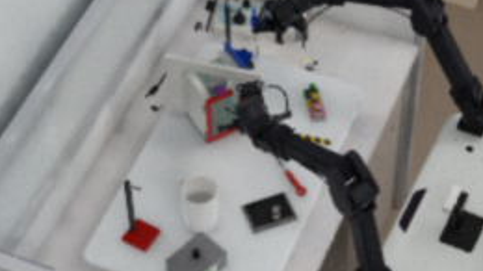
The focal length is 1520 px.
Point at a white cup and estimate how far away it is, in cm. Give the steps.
Position in the image: (205, 210)
Edge pixels: (182, 203), (217, 203)
Size in the image = 217 - 182 = 35 px
True size ≈ 8.0 cm
Distance = focal length * true size / size in the image = 1520 * 8.0 / 35 = 347.4 cm
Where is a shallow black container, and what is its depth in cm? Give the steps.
Position in the image: (262, 216)
Edge pixels: (247, 220), (291, 205)
Size in the image = sqrt((291 - 247)^2 + (220 - 205)^2) = 46 px
True size ≈ 11.0 cm
Distance = focal length * true size / size in the image = 1520 * 11.0 / 46 = 363.5 cm
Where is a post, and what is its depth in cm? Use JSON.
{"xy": [143, 238], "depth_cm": 351.1}
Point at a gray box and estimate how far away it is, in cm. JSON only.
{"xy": [184, 264], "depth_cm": 342.4}
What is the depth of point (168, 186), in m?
3.622
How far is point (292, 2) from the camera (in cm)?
365.6
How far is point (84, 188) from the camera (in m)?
3.685
